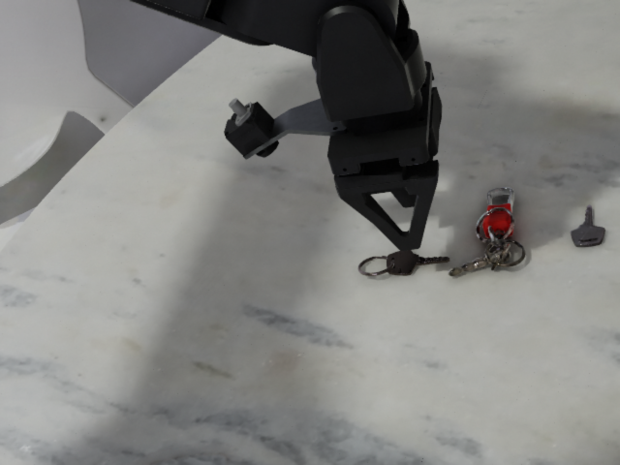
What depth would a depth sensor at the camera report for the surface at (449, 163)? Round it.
46in.
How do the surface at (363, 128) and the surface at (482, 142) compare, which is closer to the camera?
The surface at (363, 128).
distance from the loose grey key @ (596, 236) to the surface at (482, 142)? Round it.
6in.
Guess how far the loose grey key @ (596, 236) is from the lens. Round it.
42in.
